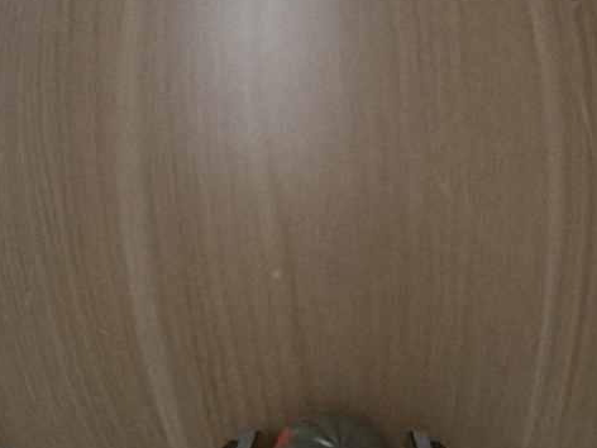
Prompt: how far is it point column 399, row 133 to point column 185, row 427
Report lengths in m.
Response: about 0.157 metres

Prompt: how far is it point column 396, row 123 to point column 349, row 210
Report lengths in m.
Response: about 0.036 metres

Prompt: how far is it point column 13, row 71 to point column 66, row 128
Report lengths in m.
Response: about 0.057 metres

Prompt: Point column 13, row 71: more than 0.09 metres from the lens or not?
Response: yes

Prompt: does point column 399, row 133 sit closer to the lens than point column 185, row 427 does
Response: yes

Prompt: how far away is point column 66, row 128 from the camera in this shot
Report lengths in m.
Response: about 0.141 metres

